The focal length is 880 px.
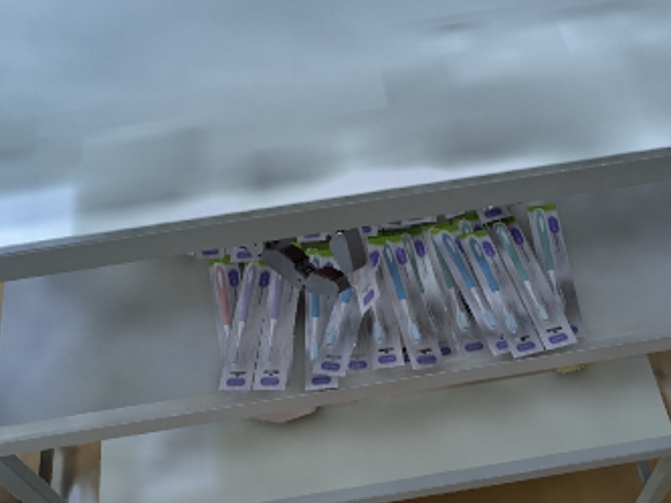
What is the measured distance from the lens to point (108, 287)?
1.386 metres

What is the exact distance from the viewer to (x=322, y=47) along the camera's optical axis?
103.4 cm

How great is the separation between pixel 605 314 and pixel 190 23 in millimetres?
700

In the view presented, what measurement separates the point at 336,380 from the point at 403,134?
1.370ft

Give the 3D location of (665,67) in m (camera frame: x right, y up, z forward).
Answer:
(0.366, 0.204, 0.964)

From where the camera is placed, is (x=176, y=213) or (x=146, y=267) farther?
(x=146, y=267)

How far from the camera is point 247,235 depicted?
3.063 feet

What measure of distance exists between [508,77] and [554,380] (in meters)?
0.905

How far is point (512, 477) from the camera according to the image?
1.647m

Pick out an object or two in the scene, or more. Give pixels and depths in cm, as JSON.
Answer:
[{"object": "purple toothbrush packet", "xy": [241, 352], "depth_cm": 126.2}]

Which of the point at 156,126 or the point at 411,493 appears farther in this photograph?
the point at 411,493

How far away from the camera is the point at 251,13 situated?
42.48 inches

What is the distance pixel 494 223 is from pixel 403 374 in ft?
0.945

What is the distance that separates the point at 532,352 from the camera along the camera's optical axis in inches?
47.77

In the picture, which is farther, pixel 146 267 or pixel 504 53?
pixel 146 267

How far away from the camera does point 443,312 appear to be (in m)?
1.298

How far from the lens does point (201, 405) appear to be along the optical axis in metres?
1.257

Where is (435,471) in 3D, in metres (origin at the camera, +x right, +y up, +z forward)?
(0.188, -0.414, 1.650)
